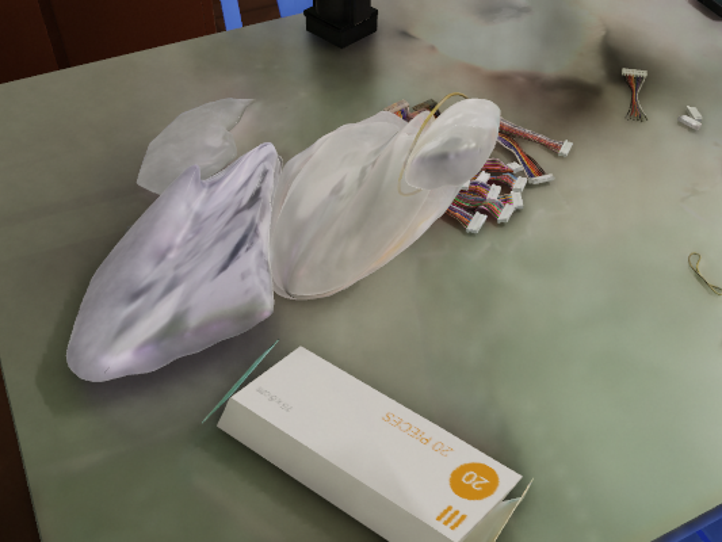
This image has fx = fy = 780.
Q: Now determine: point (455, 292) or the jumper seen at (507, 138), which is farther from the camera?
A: The jumper seen at (507, 138)
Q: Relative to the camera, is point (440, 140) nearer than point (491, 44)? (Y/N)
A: Y
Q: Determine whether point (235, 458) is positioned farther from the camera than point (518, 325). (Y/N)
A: N
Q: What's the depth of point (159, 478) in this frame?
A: About 52.0 cm
